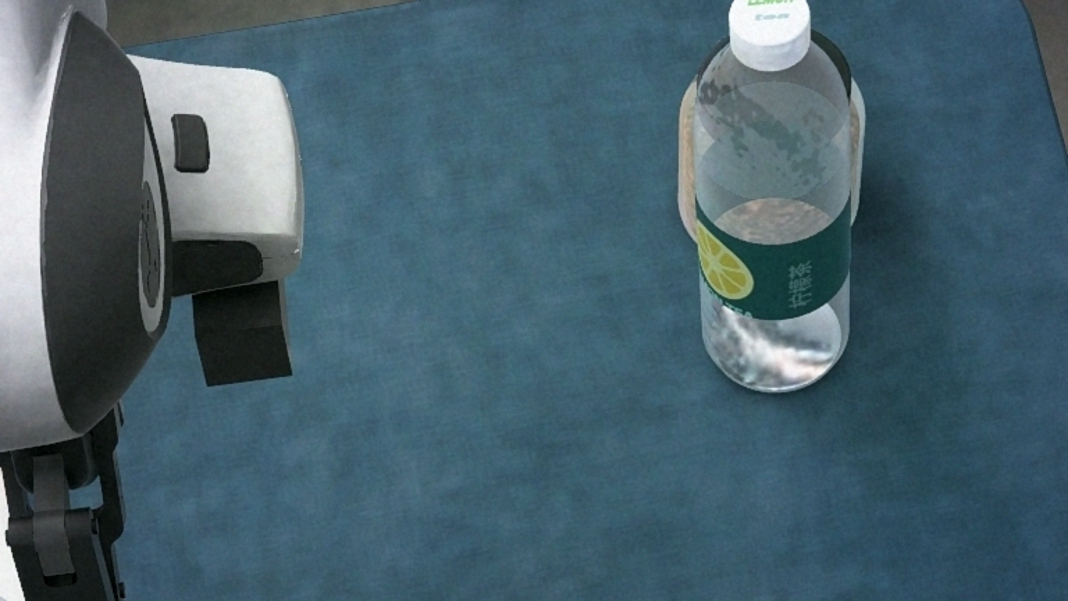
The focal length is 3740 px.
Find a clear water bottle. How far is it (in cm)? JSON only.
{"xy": [794, 331], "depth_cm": 155.5}
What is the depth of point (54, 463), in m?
1.114
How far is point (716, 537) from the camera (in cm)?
155.7
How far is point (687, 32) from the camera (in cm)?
171.8
